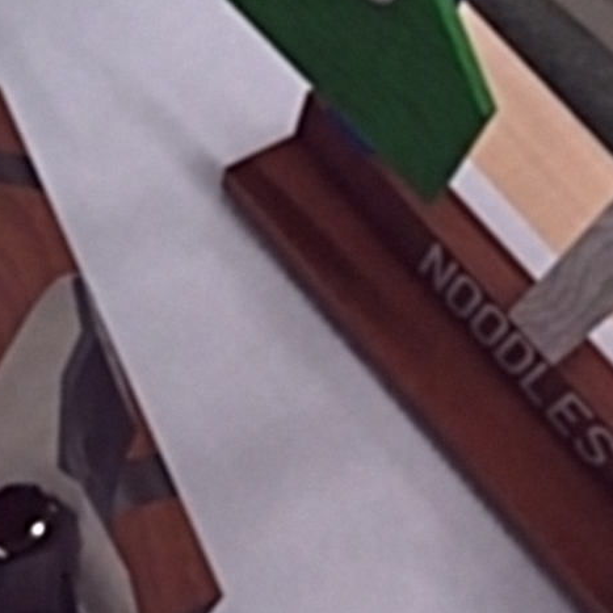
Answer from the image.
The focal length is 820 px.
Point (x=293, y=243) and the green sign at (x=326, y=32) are 90 mm apart.
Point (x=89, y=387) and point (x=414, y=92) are 177 mm apart.
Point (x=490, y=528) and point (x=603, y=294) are 107 mm apart.
